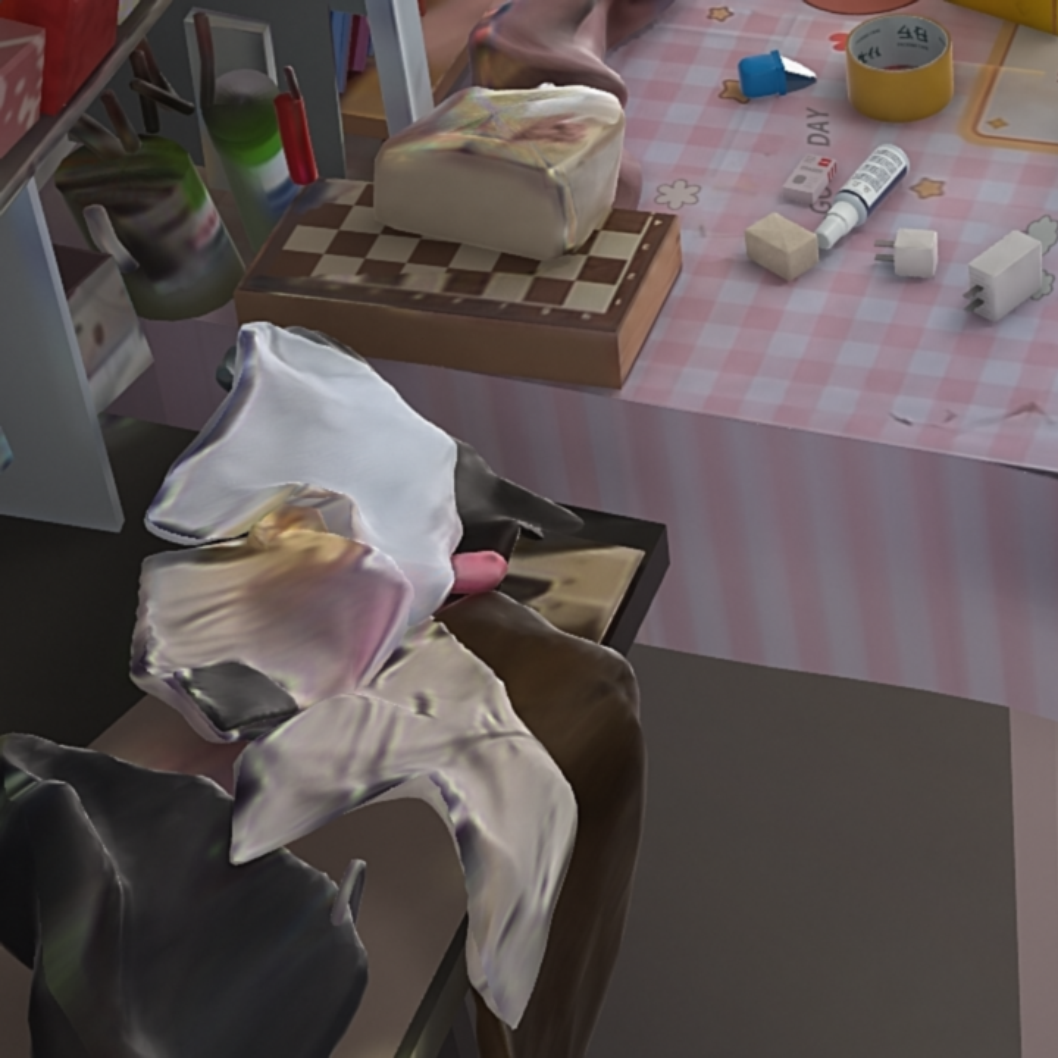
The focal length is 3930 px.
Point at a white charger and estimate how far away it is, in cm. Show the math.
Location: (994, 278)
Endpoints: (969, 301), (1041, 248)
Apparent size = sqrt((1041 - 969)^2 + (301 - 248)^2) = 89 px
True size: about 6.5 cm
Depth = focal length * true size / apparent size = 3930 * 6.5 / 89 = 287.0 cm
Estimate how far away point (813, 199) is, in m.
2.956
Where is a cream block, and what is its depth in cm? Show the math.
Location: (782, 240)
Endpoints: (747, 227), (814, 264)
Apparent size = sqrt((814 - 747)^2 + (264 - 227)^2) = 77 px
True size: about 5.6 cm
Depth = focal length * true size / apparent size = 3930 * 5.6 / 77 = 285.8 cm
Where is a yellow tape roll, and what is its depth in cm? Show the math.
Location: (891, 103)
Endpoints: (846, 70), (951, 65)
Apparent size = sqrt((951 - 846)^2 + (70 - 65)^2) = 105 px
True size: about 8.1 cm
Depth = focal length * true size / apparent size = 3930 * 8.1 / 105 = 303.2 cm
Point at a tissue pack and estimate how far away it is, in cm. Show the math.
Location: (553, 155)
Endpoints: (383, 143), (617, 182)
Apparent size = sqrt((617 - 383)^2 + (182 - 143)^2) = 237 px
True size: about 17.0 cm
Depth = focal length * true size / apparent size = 3930 * 17.0 / 237 = 281.9 cm
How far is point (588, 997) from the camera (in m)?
2.594
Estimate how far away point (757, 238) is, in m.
2.888
